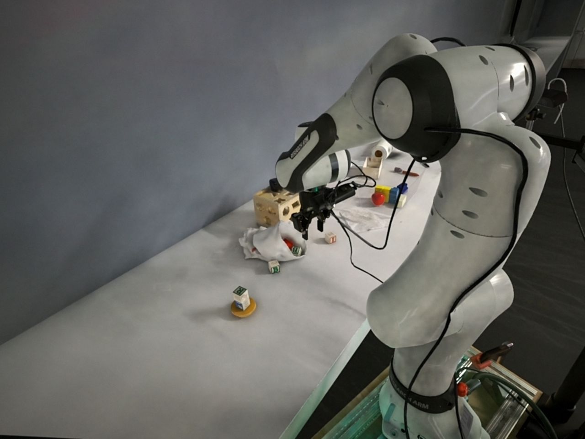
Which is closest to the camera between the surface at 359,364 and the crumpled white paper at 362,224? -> the crumpled white paper at 362,224
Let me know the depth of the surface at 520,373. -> roughly 1.79m
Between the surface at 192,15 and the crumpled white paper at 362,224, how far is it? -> roughly 0.94m
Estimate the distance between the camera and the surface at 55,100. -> roughly 0.80m
